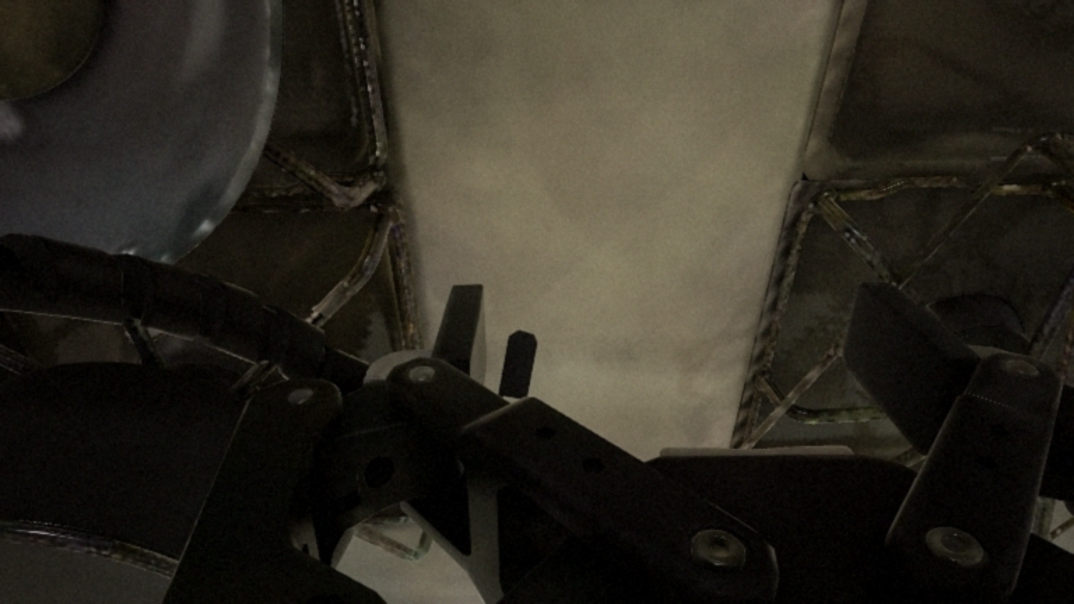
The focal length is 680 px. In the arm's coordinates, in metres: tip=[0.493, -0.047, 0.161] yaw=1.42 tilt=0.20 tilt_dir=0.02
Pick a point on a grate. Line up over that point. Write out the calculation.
Grate: pixel (379, 225)
Going straight down, the gripper lands at: (599, 120)
Gap right in the picture ~ -0.089 m
Gap up in the picture ~ -0.037 m
Picture right, in the arm's axes = (cos(yaw), sin(yaw)) = (cos(1.42), sin(1.42)) = (0.150, 0.989)
Picture up, in the arm's axes = (-sin(yaw), cos(yaw)) = (-0.989, 0.150)
Move = gap right * picture right + gap up * picture up = -0.089 * (0.150, 0.989) + (-0.037) * (-0.989, 0.150) = (0.023, -0.094) m
Target = tip + move = (0.493, -0.047) + (0.023, -0.094) = (0.516, -0.141) m
Distance to move = sqrt(0.023**2 + (-0.094)**2) = 0.097 m
Lined up to begin with (within 0.02 m)? 0.097 >= 0.02, so no
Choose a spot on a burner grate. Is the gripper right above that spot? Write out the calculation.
Burner grate: pixel (1036, 147)
Going straight down, the gripper lands at: (599, 120)
Gap right in the picture ~ 0.150 m
Gap up in the picture ~ 0.002 m
Picture right, in the arm's axes = (cos(yaw), sin(yaw)) = (cos(1.42), sin(1.42)) = (0.150, 0.989)
Picture up, in the arm's axes = (-sin(yaw), cos(yaw)) = (-0.989, 0.150)
Move = gap right * picture right + gap up * picture up = 0.150 * (0.150, 0.989) + 0.002 * (-0.989, 0.150) = (0.021, 0.149) m
Target = tip + move = (0.493, -0.047) + (0.021, 0.149) = (0.514, 0.102) m
Distance to move = sqrt(0.021**2 + 0.149**2) = 0.150 m
Lined up (within 0.02 m)? 0.150 >= 0.02, so no
